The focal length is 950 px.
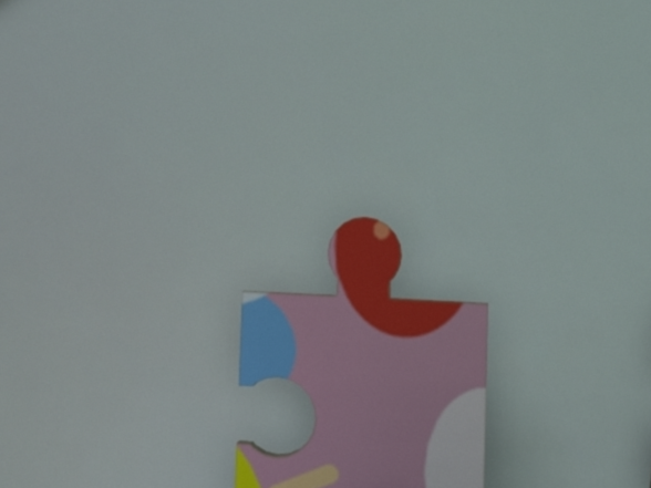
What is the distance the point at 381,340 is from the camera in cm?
11.2

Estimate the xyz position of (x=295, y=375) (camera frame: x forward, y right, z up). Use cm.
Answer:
(11.3, -0.4, -1.6)

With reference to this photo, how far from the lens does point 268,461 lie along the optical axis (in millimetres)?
113

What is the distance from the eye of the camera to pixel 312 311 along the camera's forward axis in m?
0.11

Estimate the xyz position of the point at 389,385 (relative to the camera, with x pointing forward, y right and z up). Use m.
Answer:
(0.112, 0.007, -0.017)

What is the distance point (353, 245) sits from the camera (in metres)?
0.11

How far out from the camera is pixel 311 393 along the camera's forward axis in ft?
0.37

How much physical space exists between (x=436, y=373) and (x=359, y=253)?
0.055 ft

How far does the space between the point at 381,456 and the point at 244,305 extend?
0.02m

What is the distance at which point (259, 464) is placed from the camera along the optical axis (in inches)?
4.47

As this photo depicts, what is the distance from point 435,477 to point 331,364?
0.02 meters

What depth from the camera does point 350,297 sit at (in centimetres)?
11.3

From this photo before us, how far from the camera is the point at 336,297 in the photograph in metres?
0.11

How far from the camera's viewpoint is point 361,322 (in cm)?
11.3

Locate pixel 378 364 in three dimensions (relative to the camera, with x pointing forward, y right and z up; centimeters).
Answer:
(11.2, 0.6, -1.4)

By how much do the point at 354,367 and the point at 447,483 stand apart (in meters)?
0.02
